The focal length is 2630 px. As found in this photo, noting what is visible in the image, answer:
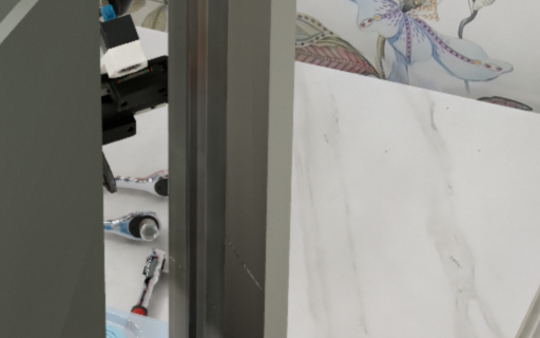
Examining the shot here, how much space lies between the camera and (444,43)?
8.763ft

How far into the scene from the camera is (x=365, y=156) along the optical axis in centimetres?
253.3

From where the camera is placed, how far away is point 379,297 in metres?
2.352

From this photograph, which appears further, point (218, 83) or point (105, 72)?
point (105, 72)

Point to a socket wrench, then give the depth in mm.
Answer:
[145,224], 2377 mm

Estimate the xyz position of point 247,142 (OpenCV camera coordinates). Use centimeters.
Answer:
(-1.1, -1.2, 121.8)

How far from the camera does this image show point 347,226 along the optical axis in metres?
2.439

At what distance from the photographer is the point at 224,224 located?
124.9 centimetres

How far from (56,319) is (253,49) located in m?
0.194

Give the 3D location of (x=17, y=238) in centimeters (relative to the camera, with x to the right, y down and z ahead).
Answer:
(-9.5, 2.6, 99.2)

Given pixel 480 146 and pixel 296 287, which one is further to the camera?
pixel 480 146

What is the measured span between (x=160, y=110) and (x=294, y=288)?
1.028ft

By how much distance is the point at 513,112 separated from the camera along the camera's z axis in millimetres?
2601

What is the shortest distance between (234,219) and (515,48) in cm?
142.7

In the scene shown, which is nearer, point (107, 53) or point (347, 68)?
point (107, 53)

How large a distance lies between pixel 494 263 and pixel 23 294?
4.651 feet

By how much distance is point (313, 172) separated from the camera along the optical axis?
2509 millimetres

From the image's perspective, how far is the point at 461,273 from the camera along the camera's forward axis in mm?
2383
